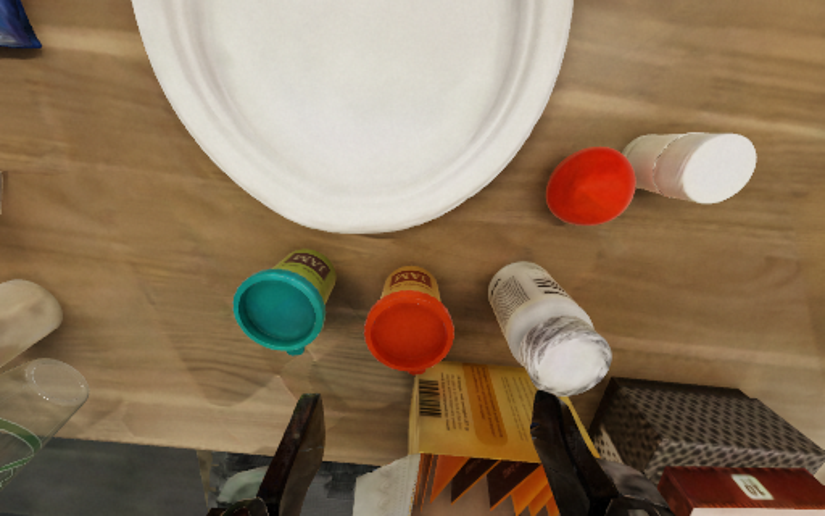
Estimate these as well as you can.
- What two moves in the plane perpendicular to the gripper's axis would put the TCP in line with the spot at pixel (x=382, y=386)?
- Left by 3.1 cm and down by 10.3 cm
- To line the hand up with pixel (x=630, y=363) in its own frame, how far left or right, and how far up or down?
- Right by 17.0 cm and down by 7.7 cm
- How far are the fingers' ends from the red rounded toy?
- 13.1 cm
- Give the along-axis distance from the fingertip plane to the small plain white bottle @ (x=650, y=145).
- 8.6 cm
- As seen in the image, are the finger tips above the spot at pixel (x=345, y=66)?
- No
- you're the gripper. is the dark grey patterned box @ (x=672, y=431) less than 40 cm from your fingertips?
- Yes
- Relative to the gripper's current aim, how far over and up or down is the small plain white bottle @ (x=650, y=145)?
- Right by 12.6 cm and up by 8.9 cm
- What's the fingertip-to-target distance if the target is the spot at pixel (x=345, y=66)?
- 17.6 cm
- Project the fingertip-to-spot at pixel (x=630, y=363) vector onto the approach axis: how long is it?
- 10.3 cm
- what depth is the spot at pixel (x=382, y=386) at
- 26.7 cm
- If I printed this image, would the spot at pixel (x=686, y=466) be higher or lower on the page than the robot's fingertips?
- Lower
